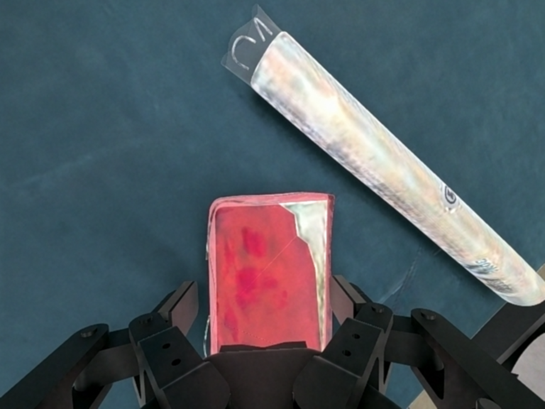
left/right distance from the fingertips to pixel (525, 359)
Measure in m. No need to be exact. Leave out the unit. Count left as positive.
-0.28

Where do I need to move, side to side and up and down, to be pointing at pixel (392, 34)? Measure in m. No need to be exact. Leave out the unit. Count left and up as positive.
-0.10, 0.19

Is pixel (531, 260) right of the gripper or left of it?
right

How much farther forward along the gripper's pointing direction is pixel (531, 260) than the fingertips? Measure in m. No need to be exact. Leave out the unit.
0.08

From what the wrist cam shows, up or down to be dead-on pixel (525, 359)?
down

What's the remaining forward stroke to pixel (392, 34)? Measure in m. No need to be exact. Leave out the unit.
0.04

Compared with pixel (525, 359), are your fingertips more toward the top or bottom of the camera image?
top

